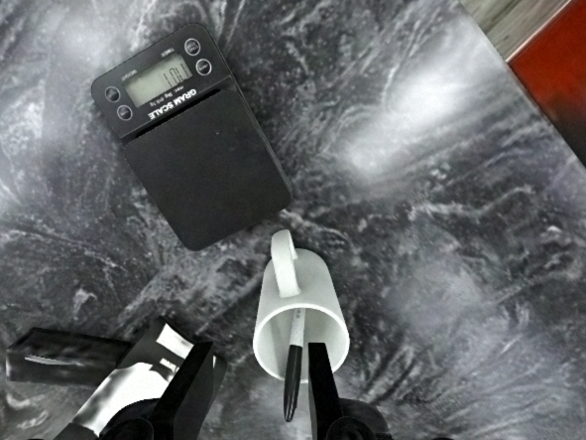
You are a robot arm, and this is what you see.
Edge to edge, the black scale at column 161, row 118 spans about 13.0 centimetres.
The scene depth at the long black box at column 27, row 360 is 28.6 centimetres.
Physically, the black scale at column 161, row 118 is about 19.4 centimetres in length.
